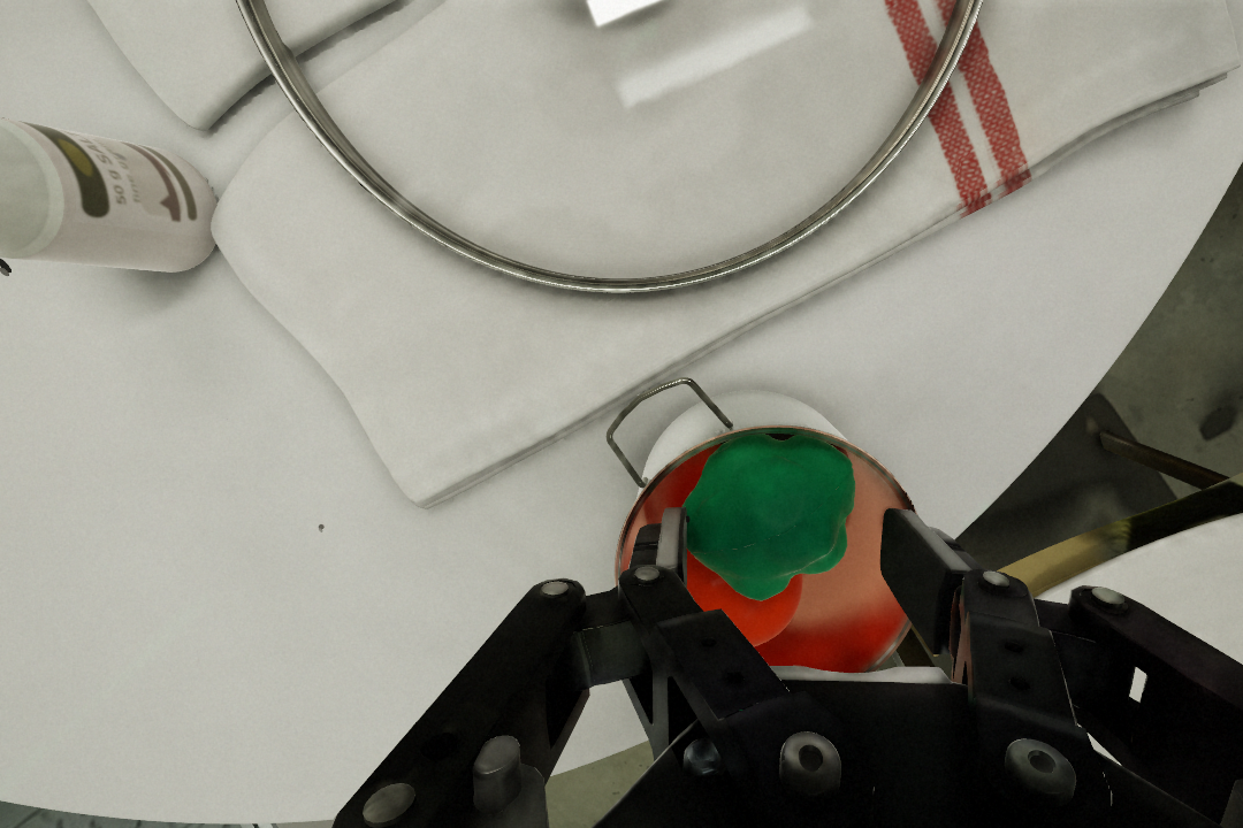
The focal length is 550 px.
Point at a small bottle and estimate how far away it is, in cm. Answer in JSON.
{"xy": [153, 207], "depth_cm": 17.9}
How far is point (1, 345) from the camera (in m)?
0.215
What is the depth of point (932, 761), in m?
0.072
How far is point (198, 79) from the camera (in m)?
0.186
